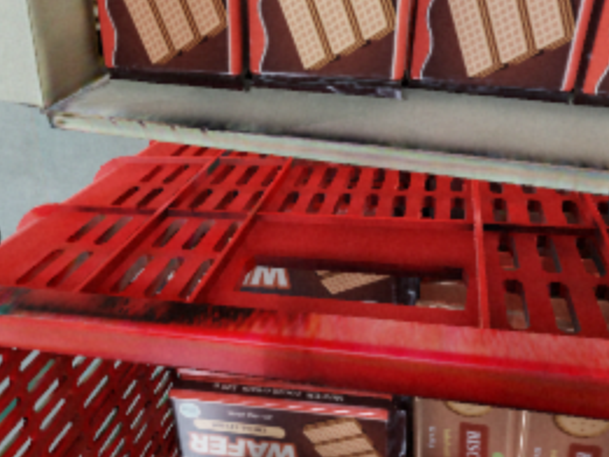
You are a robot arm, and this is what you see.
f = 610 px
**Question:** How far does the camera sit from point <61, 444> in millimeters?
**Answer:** about 386 mm

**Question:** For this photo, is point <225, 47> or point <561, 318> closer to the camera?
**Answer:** point <225, 47>

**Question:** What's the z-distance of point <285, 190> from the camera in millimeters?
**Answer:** about 338 mm

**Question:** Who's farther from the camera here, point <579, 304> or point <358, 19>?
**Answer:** point <358, 19>

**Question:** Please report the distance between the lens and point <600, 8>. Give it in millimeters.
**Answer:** about 309 mm

